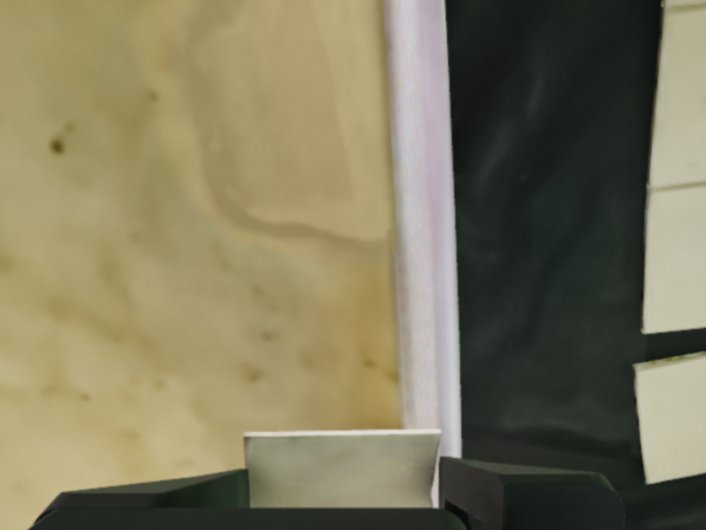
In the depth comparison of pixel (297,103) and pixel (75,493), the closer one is pixel (75,493).
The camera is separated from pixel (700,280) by 24 cm.
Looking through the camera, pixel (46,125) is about 21 cm away.
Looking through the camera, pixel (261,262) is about 23 cm away.
